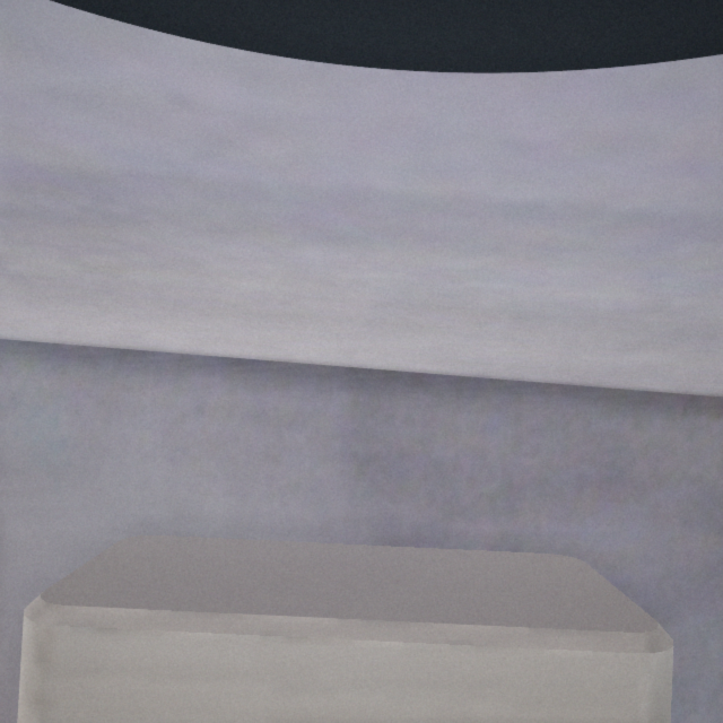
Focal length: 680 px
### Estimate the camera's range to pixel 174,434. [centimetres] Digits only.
12.3

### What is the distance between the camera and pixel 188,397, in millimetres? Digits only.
124

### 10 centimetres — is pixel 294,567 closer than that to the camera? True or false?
True.

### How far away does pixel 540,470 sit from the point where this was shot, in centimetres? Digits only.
12.2

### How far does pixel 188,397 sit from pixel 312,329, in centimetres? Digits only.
5.9

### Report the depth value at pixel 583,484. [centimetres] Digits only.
12.2

